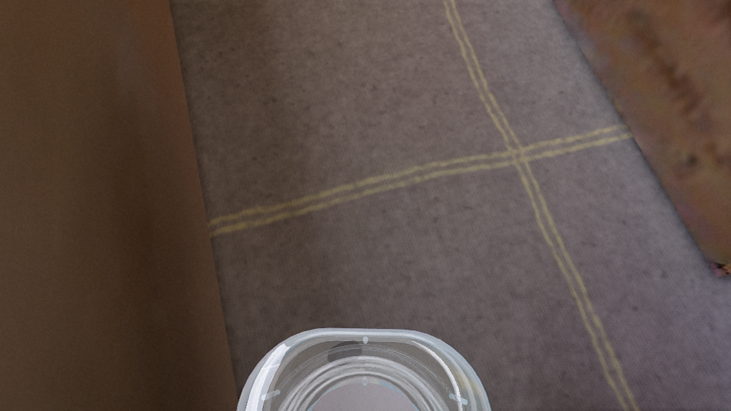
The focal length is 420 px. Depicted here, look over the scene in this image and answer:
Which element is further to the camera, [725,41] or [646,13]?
[646,13]

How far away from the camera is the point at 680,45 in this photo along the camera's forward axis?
153 mm

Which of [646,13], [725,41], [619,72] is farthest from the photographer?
[619,72]

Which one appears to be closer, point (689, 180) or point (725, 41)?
point (725, 41)

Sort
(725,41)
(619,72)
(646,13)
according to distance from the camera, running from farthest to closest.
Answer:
(619,72) → (646,13) → (725,41)

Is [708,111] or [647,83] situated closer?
[708,111]

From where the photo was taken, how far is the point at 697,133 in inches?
6.17

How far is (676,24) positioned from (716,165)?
0.054 meters

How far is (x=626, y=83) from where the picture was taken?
0.182 meters

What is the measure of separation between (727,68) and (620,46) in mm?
48

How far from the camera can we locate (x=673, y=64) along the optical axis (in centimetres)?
15.8

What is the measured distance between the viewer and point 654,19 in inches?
6.31

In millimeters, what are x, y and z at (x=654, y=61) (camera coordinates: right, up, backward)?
(115, 57, -165)

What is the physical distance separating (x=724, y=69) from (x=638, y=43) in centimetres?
3.7

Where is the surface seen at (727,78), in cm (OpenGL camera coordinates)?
(12.2, 4.3, -14.0)

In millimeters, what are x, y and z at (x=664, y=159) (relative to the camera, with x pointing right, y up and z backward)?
(125, 19, -174)

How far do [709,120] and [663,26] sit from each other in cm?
3.9

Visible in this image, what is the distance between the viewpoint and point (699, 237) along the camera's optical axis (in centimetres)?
16.9

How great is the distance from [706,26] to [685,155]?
0.158 ft

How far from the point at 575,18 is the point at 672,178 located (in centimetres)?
8.8

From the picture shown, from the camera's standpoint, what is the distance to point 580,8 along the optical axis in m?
0.197

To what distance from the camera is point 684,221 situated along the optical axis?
17.3 centimetres

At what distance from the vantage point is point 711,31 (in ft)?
0.462
